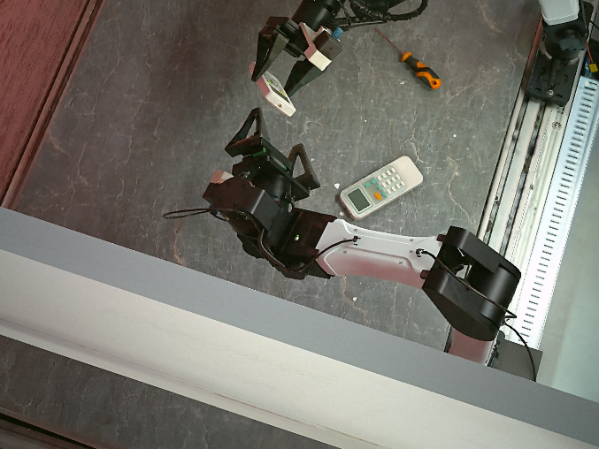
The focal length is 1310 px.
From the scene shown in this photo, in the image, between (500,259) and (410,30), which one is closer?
(500,259)

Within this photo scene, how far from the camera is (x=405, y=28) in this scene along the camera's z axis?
2213 mm

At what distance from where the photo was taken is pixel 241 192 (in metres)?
1.70

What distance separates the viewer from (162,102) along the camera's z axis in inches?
84.07

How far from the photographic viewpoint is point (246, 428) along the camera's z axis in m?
1.96

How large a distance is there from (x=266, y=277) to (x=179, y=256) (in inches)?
5.53

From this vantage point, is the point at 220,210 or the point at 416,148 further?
the point at 416,148

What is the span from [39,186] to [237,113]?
340 mm

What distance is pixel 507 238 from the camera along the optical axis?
6.881ft

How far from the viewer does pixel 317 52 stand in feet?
6.20

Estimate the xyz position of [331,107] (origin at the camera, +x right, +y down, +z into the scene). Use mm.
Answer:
(52, -193, 2152)

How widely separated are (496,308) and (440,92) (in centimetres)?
65.8

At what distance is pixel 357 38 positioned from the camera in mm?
2200

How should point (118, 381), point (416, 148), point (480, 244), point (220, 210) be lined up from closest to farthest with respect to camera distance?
point (480, 244) < point (220, 210) < point (118, 381) < point (416, 148)

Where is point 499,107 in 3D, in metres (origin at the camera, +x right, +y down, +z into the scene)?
(0.331, -0.194, 2.171)

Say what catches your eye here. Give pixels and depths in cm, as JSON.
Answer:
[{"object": "white remote control", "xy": [269, 80], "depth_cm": 196.1}]

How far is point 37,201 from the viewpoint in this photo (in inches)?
81.18

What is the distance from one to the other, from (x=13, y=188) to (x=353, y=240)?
26.73 inches
